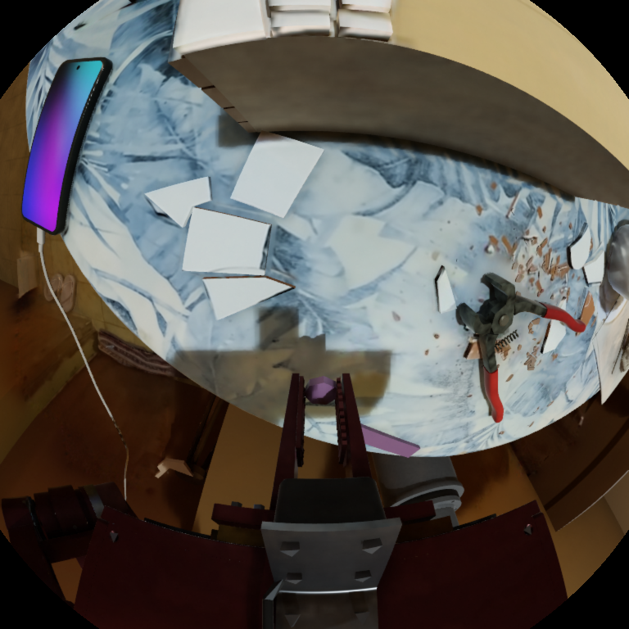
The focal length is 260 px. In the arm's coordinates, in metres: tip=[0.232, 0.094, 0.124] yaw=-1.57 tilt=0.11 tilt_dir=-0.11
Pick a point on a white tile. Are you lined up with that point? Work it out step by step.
White tile: pixel (185, 201)
Where the gripper would land: (318, 335)
Offset right in the picture ≈ -0.085 m
Offset up in the picture ≈ 0.100 m
Picture right, in the arm's axes = (cos(yaw), sin(yaw)) = (cos(-1.57), sin(-1.57)) = (0.001, -1.000)
Picture up, in the arm's axes = (-sin(yaw), cos(yaw)) = (1.000, 0.001)
Move = offset right × picture right + offset up × picture up = -0.085 × (0.001, -1.000) + 0.100 × (1.000, 0.001) = (0.100, 0.085) m
Goal = tip + move = (0.232, 0.094) + (0.100, 0.085) = (0.332, 0.179) m
Length of the move = √(0.100² + 0.085²) = 0.131 m
Lined up (within 0.02 m)? 0.131 ≥ 0.02, so no
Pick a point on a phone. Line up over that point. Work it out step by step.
Phone: pixel (54, 182)
Where the gripper would land: (318, 335)
Offset right in the picture ≈ -0.215 m
Offset up in the picture ≈ 0.143 m
Picture right, in the arm's axes = (cos(yaw), sin(yaw)) = (cos(-1.57), sin(-1.57)) = (0.001, -1.000)
Picture up, in the arm's axes = (-sin(yaw), cos(yaw)) = (1.000, 0.001)
Move = offset right × picture right + offset up × picture up = -0.215 × (0.001, -1.000) + 0.143 × (1.000, 0.001) = (0.143, 0.215) m
Goal = tip + move = (0.232, 0.094) + (0.143, 0.215) = (0.375, 0.309) m
Length of the move = √(0.143² + 0.215²) = 0.258 m
Lined up to begin with (within 0.02 m)? 0.258 ≥ 0.02, so no
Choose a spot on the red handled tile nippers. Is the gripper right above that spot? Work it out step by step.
Red handled tile nippers: pixel (491, 323)
Where the gripper would land: (318, 335)
Offset right in the picture ≈ 0.133 m
Offset up in the picture ≈ 0.019 m
Picture right, in the arm's axes = (cos(yaw), sin(yaw)) = (cos(-1.57), sin(-1.57)) = (0.001, -1.000)
Picture up, in the arm's axes = (-sin(yaw), cos(yaw)) = (1.000, 0.001)
Move = offset right × picture right + offset up × picture up = 0.133 × (0.001, -1.000) + 0.019 × (1.000, 0.001) = (0.019, -0.133) m
Goal = tip + move = (0.232, 0.094) + (0.019, -0.133) = (0.251, -0.039) m
Length of the move = √(0.019² + (-0.133)²) = 0.134 m
Lined up (within 0.02 m)? 0.134 ≥ 0.02, so no
